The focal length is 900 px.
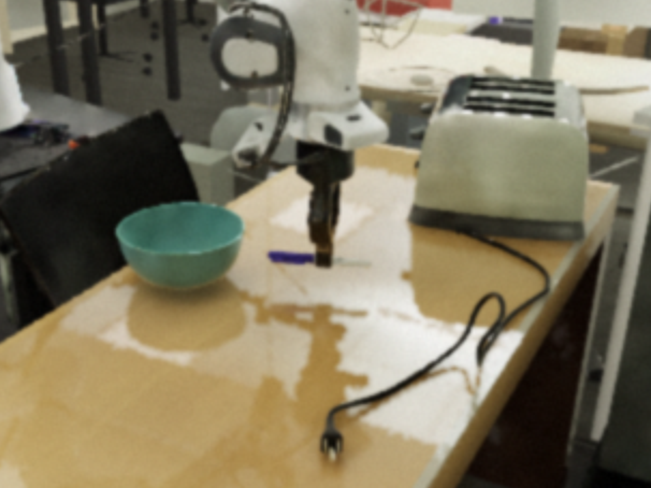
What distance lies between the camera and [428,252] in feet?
4.340

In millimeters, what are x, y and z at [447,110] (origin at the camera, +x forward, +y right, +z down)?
(1370, 183, -198)

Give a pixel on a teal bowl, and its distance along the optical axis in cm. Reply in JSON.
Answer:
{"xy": [151, 246], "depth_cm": 127.1}

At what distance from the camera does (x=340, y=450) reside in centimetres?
88.1

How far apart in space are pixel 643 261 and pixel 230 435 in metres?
1.265

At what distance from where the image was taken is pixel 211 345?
1075mm

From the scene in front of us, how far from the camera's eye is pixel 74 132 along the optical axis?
164.3 cm

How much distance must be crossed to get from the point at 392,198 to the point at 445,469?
0.684m

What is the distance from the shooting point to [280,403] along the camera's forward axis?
0.968 m

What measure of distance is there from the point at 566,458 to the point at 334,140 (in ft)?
3.302

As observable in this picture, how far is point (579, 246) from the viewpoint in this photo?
1353 mm

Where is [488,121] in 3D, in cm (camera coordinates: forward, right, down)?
(133.3, 23.8, -17.7)

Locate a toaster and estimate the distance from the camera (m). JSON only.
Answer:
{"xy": [480, 130], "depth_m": 1.338}

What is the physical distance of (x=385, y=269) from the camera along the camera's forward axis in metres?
1.269

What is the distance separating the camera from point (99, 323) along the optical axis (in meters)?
1.116

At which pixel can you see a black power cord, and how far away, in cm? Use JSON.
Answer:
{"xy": [329, 435], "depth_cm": 87.6}
